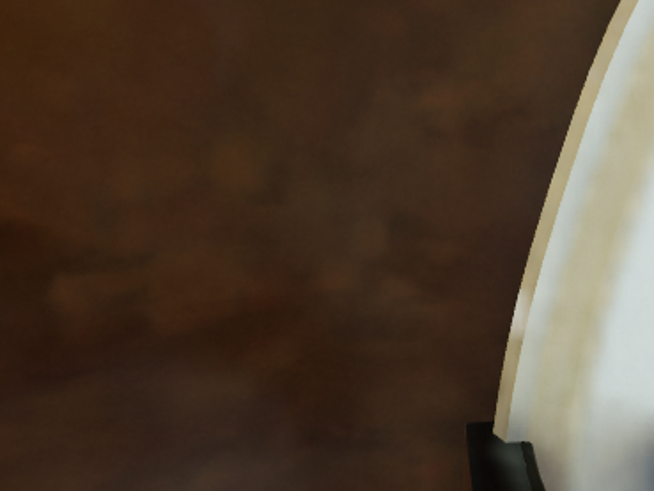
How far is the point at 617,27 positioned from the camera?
15.0 cm

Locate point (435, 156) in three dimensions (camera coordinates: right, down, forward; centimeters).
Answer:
(1.4, -1.1, 18.7)

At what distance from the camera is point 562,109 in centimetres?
19.2

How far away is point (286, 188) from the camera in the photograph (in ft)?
0.592

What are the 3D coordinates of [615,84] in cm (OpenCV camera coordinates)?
(3.0, -1.7, 15.0)

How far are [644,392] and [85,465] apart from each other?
2.76 inches

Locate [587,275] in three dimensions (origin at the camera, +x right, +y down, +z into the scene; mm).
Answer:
(28, 3, 152)

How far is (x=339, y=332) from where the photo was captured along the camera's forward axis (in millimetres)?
187

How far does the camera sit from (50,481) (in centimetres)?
17.7

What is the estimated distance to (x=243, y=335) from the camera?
0.182m

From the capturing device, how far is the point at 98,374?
176 mm

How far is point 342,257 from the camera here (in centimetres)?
18.5

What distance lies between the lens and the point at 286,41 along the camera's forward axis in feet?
0.580
